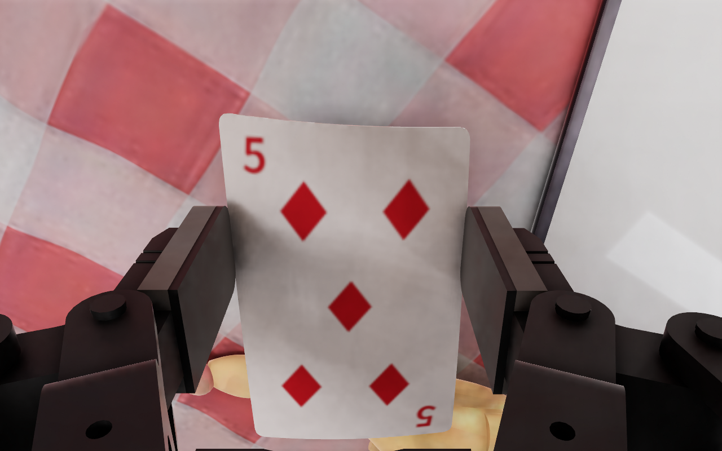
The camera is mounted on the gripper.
Query: How much more distant than point [277, 163] is point [610, 61] in cm?
Result: From the viewpoint, point [610, 61] is farther than point [277, 163] by approximately 4.3 centimetres.
Query: Tell me the distance from the camera to point [75, 70]. I need it in cm.
Result: In this image, the depth of point [75, 70] is roughly 16.8 centimetres.
Query: How much farther than the rectangular card seen at [347, 255] is point [644, 293] from the camera in cm?
Result: The range offset of point [644, 293] beyond the rectangular card seen at [347, 255] is 6.9 centimetres.
Query: Tell me how far into the scene point [711, 224] sits, measured from the camera. I need it in cm.
Result: The distance between the camera and point [711, 224] comes out to 18.6 centimetres.
Query: From this vantage point, how far off is point [489, 427] in cm?
Result: The camera sees point [489, 427] at a depth of 19.1 centimetres.
Query: how far point [489, 427] from point [75, 70]
I need it in cm.
Result: The distance of point [489, 427] from point [75, 70] is about 17.6 centimetres.
